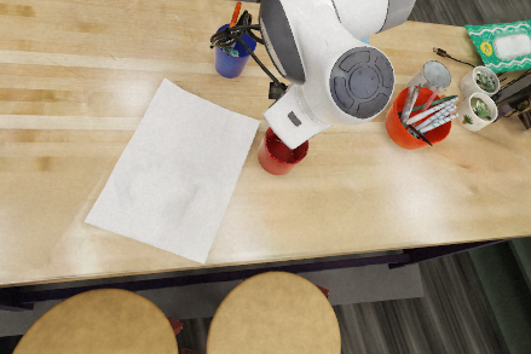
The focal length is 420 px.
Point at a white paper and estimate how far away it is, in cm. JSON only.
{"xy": [189, 138], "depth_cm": 80.2}
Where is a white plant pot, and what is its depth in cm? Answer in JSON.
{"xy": [475, 76], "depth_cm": 106.3}
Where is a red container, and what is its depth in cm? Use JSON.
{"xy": [398, 129], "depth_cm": 89.7}
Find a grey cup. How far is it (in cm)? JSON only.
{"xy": [438, 71], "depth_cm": 98.8}
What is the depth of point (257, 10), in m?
0.98
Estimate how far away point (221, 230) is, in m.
0.76
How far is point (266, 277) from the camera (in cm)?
106.3
